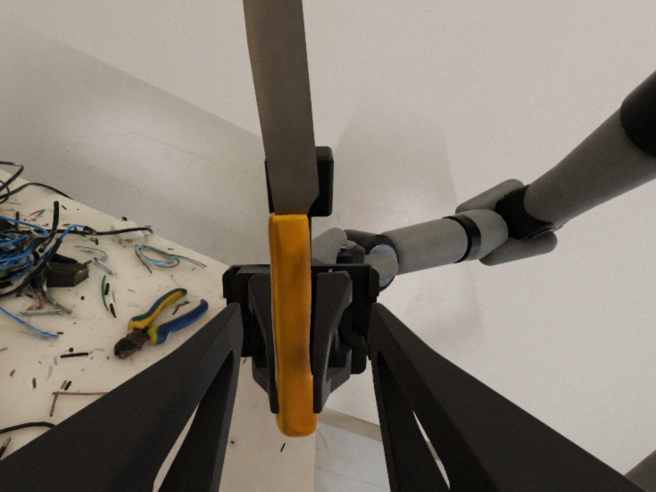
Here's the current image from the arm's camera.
Operator: Depth of the black angular block at [60, 271] from the viewer, in millimeters?
Robot: 397
Operator: I'd like the distance from the camera to the knife at [284, 102]. Report lengths in millimeters.
Robot: 101
Operator: How far is the knife at [284, 102] located from the black angular block at [60, 271], in millimeters?
Robot: 429
Operator: How far is it from pixel [422, 442] over to pixel [387, 451], in millimeters?
Robot: 10
Operator: At what distance from the camera does pixel [260, 35] appear, in millimeters?
Robot: 94
Operator: How much distance lies between pixel [301, 411] and pixel [211, 471], point to point, in millimeters?
Robot: 63
